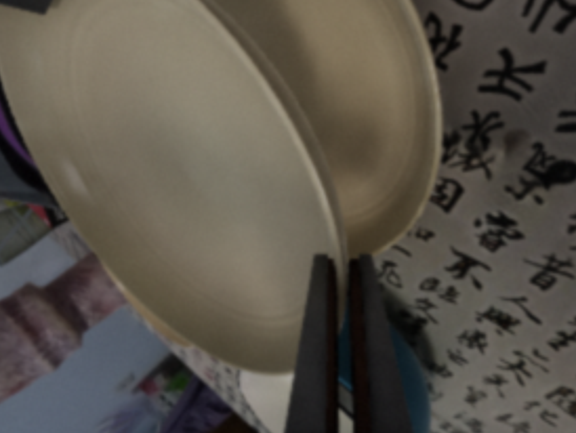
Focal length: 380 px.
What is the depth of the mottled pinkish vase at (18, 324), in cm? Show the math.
Physical span ~ 13.1 cm
Opposite edges: (1, 298), (50, 372)
Span in the image = sqrt((50 - 1)**2 + (372 - 298)**2) = 89 px
Distance = focal length * physical span / span in the image = 380 * 13.1 / 89 = 55.9 cm
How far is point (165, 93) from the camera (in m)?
0.157
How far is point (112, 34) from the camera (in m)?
0.157
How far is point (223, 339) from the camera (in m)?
0.208
